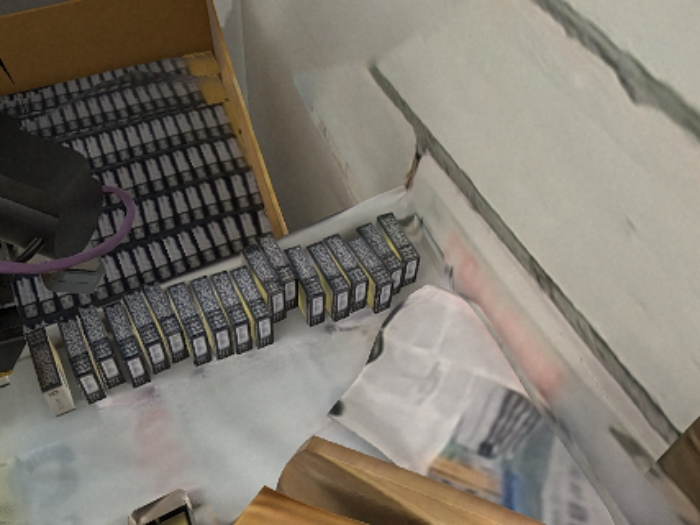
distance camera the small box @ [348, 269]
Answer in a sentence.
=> From the viewpoint of this photo, the small box @ [348, 269] is 70.2 centimeters away.
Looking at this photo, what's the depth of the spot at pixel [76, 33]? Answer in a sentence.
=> From the lens, the spot at pixel [76, 33] is about 109.2 centimeters away.
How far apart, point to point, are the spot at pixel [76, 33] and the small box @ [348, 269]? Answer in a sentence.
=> In the real scene, the spot at pixel [76, 33] and the small box @ [348, 269] are separated by 68.1 centimeters, point to point.
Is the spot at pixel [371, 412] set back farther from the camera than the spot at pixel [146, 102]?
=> nope
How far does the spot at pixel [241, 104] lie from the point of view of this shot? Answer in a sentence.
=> The z-distance from the camera to the spot at pixel [241, 104] is 93.7 centimeters.
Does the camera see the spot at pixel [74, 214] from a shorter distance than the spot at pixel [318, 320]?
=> yep
